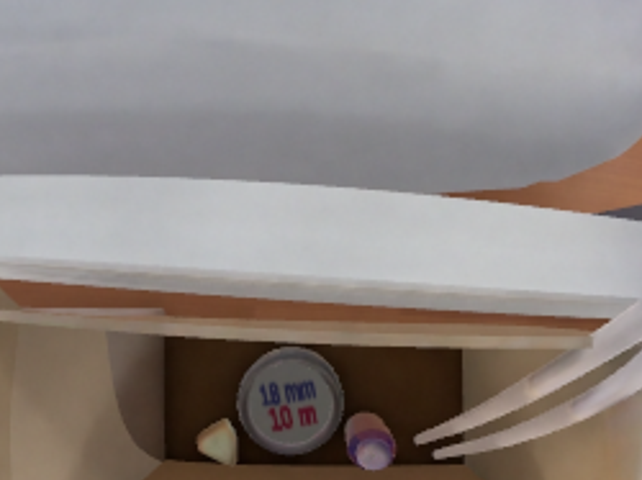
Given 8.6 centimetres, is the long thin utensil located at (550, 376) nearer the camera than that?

no

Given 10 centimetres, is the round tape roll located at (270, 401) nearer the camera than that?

no

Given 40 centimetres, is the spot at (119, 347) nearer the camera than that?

yes

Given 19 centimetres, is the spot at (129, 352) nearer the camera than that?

no

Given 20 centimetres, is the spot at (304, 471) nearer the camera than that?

no

